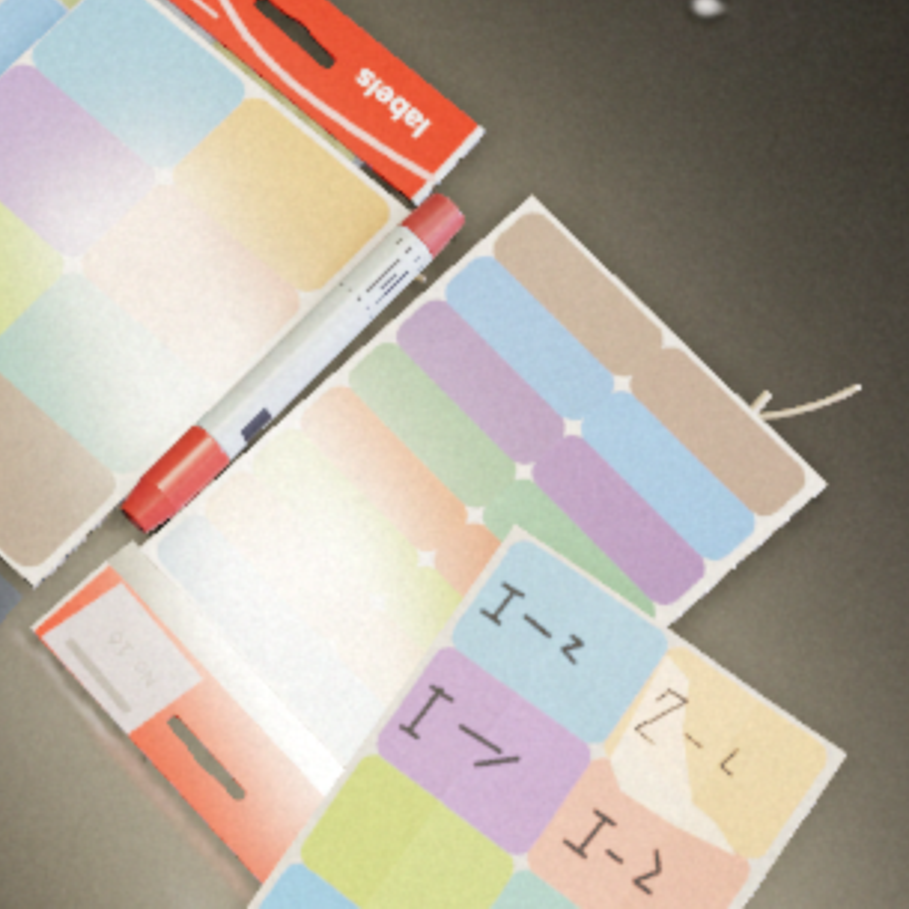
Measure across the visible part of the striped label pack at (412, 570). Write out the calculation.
Actual span ≈ 21.9 cm
Opposite edges: (168, 780), (682, 340)
Span in pixels = √((682 − 168)² + (780 − 340)²) = 677 px
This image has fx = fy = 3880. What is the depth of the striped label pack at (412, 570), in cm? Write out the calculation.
Distance from the camera = focal length × actual span ÷ span in pixels = 3880 × 21.9 ÷ 677 = 125.5 cm
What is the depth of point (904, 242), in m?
1.271
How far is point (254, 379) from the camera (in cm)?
124.7
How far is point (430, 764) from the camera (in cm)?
121.3
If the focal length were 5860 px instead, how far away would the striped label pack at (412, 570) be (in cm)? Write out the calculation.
Distance from the camera = focal length × actual span ÷ span in pixels = 5860 × 21.9 ÷ 677 = 189.6 cm
